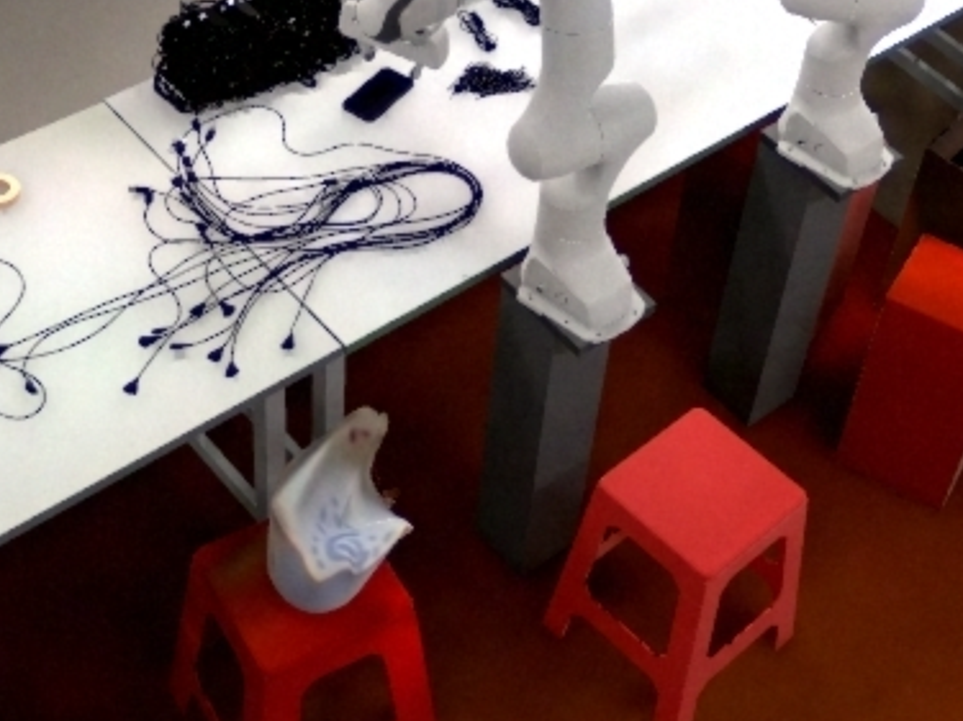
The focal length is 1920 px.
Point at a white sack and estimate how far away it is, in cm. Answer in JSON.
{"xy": [322, 573], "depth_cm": 292.7}
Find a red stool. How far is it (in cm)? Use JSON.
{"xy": [252, 622], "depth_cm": 303.3}
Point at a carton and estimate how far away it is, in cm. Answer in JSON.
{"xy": [948, 301], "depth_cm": 362.0}
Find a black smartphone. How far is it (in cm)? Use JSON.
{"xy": [371, 96], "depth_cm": 347.6}
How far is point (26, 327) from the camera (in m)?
3.032
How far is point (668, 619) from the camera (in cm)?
366.4
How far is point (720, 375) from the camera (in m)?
4.002
